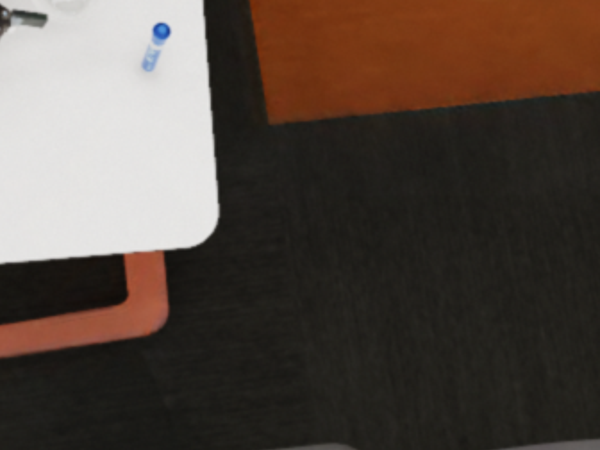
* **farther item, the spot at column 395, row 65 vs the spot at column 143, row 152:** The spot at column 395, row 65
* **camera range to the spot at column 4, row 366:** 2.40 meters
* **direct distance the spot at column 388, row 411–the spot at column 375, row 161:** 0.37 meters
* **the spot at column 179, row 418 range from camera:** 2.44 meters
